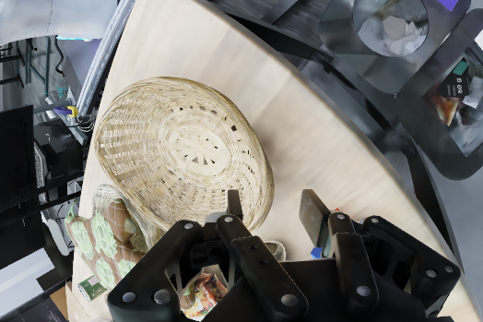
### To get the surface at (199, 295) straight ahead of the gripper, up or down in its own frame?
down

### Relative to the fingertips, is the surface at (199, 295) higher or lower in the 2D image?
lower

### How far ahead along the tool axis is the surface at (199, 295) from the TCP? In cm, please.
approximately 10.8cm

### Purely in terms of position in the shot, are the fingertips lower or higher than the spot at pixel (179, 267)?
higher

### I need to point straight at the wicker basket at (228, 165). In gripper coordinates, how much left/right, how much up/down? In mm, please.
left 24mm, down 12mm

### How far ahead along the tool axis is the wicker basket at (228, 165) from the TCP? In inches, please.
approximately 4.4in

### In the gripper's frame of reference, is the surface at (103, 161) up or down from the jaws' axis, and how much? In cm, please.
down 1.6cm

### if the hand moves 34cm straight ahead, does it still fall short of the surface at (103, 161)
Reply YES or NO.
NO

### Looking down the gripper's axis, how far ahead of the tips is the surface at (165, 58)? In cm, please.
approximately 16.4cm

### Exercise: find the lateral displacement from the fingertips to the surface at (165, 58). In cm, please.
left 9.8cm

